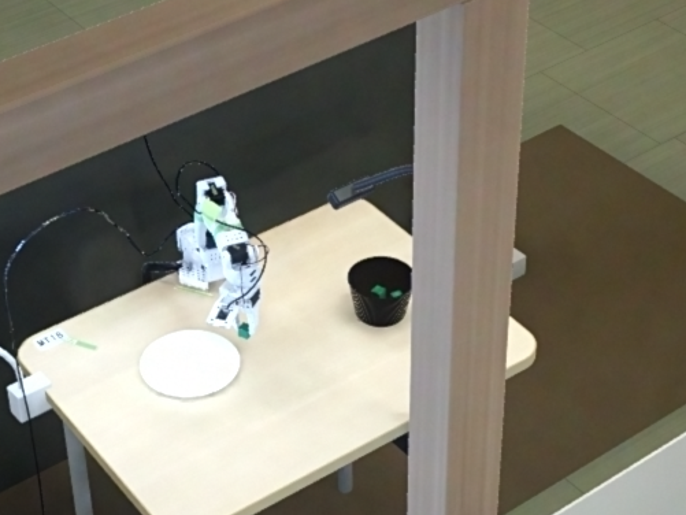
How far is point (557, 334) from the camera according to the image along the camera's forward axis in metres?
4.380

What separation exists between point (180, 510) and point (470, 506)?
892mm

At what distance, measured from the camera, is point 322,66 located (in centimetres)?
394.3

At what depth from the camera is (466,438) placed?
2049 millimetres

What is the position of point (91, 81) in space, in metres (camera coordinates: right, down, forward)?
(-0.206, -0.144, 1.436)

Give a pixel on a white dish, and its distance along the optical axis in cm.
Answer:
[191,351], 321.7 cm

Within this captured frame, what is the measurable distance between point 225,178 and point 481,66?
7.292ft

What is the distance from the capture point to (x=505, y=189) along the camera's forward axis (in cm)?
186.1

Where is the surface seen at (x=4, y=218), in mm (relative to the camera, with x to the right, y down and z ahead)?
(-688, -79, 3577)

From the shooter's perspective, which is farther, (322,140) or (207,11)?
(322,140)

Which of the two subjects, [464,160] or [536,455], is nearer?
[464,160]

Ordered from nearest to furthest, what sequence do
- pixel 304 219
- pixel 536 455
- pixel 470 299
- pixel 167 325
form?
pixel 470 299
pixel 167 325
pixel 304 219
pixel 536 455

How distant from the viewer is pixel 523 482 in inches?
156.64

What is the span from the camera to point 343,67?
3987mm

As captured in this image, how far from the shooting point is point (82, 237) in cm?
373.9

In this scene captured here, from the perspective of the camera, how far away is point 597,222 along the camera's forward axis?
4.744 m

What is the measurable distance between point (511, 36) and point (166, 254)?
7.416 ft

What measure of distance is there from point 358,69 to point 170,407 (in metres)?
1.201

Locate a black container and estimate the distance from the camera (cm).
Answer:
(360,289), 331.6 cm
